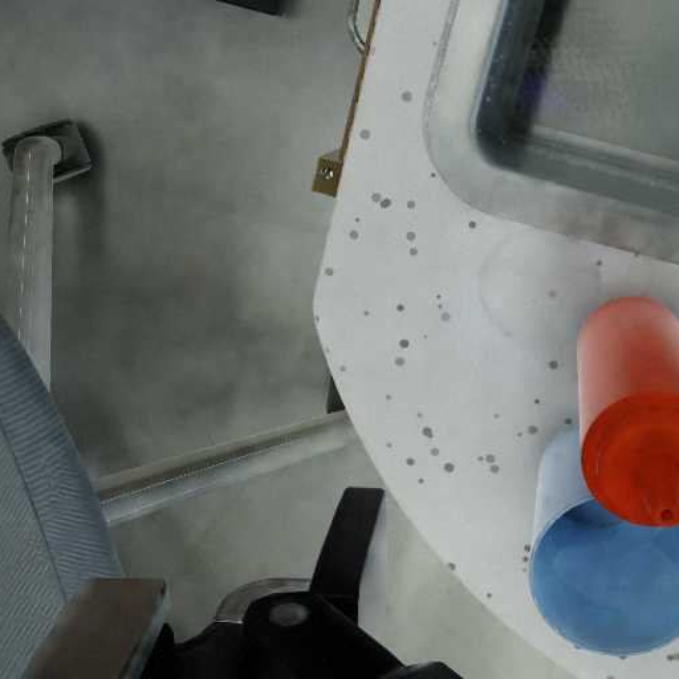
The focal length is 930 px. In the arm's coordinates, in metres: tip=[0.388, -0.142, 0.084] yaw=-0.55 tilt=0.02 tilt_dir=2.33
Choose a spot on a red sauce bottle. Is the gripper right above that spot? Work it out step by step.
Red sauce bottle: at (657, 429)
Spot straight below the gripper: (574, 311)
Offset right in the image: about 0.012 m
Offset up in the image: about -0.003 m
Image right, in the arm's axes = (cos(yaw), sin(yaw)) = (cos(-0.55), sin(-0.55)) = (0.853, -0.523)
Image up, in the arm's axes = (-sin(yaw), cos(yaw)) = (0.523, 0.853)
Move = offset right * image right + offset up * image up = 0.012 * (0.853, -0.523) + (-0.003) * (0.523, 0.853) = (0.009, -0.009) m
Target = tip + move = (0.388, -0.142) + (0.009, -0.009) = (0.397, -0.151) m
Distance to move = sqrt(0.009^2 + (-0.009)^2) = 0.013 m
Lined up (within 0.02 m)? 0.013 < 0.02, so yes
